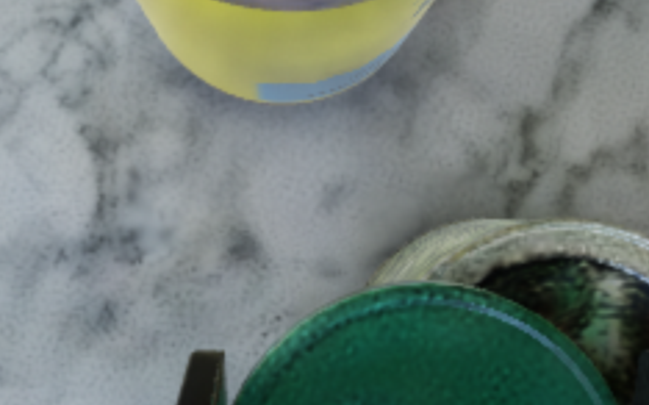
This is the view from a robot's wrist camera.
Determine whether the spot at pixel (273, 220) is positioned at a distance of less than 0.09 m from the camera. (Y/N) N
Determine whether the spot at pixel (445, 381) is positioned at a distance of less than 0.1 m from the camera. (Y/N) N
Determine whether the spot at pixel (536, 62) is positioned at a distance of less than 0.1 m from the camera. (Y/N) N
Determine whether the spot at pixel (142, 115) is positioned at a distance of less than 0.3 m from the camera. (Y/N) Y
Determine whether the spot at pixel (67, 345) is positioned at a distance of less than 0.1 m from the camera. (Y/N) N
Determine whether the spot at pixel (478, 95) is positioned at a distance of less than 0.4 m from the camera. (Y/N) Y
